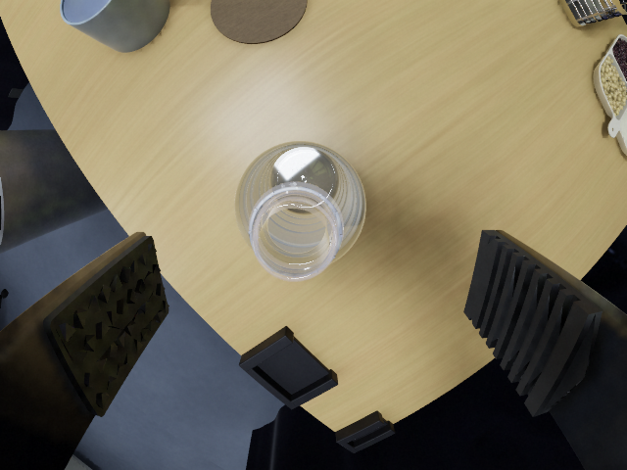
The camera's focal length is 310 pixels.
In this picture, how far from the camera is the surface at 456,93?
27.7 centimetres

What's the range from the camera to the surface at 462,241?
32.1 centimetres

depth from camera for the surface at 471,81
27.3 centimetres

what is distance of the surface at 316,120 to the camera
28.6 centimetres

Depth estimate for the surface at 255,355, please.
33.2 centimetres

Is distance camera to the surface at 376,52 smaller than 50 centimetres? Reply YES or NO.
YES

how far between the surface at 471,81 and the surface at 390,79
9.5 centimetres

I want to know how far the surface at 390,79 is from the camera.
27.5 centimetres

